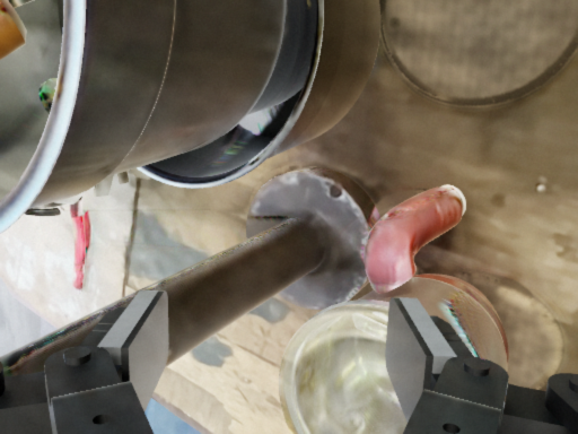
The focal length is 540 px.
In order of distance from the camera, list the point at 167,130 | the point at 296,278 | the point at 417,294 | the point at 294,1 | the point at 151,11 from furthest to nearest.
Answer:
the point at 296,278 > the point at 417,294 > the point at 294,1 > the point at 167,130 > the point at 151,11

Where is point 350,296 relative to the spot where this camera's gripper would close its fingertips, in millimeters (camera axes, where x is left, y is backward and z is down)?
(-43, -200, 21)

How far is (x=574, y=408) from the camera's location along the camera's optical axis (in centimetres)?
9.4

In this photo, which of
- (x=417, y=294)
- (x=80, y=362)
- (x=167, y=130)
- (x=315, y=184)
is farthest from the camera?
(x=315, y=184)

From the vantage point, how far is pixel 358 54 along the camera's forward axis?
0.247 metres

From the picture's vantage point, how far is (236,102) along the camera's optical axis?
0.193m

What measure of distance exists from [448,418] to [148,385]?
77mm

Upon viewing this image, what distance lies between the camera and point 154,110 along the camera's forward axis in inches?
6.01

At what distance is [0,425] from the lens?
97 millimetres

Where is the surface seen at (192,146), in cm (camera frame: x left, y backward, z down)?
(3.6, -20.3, -2.7)

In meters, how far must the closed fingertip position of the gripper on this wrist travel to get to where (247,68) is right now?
0.089

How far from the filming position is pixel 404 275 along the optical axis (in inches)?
10.20

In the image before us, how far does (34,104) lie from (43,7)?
4.6 centimetres

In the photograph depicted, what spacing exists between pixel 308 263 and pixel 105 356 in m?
0.228

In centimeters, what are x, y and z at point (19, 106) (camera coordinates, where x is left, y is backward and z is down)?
(11.1, -22.1, -4.5)

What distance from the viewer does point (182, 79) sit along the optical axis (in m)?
0.155

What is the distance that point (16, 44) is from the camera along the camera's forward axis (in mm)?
175

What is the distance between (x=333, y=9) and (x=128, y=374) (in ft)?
0.520

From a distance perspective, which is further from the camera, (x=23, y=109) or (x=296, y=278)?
(x=296, y=278)

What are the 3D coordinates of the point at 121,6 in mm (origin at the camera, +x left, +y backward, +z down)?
(37, -120, -47)

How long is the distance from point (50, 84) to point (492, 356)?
0.235 metres

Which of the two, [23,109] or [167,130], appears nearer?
[167,130]

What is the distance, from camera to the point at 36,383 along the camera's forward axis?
105 mm

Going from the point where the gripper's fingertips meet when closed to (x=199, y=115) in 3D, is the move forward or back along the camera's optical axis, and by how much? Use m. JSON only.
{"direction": "forward", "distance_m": 0.027}

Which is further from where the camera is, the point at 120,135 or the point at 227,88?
the point at 227,88

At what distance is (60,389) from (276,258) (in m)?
0.209

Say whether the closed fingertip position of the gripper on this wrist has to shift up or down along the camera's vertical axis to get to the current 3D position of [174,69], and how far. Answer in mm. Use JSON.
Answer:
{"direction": "up", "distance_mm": 72}
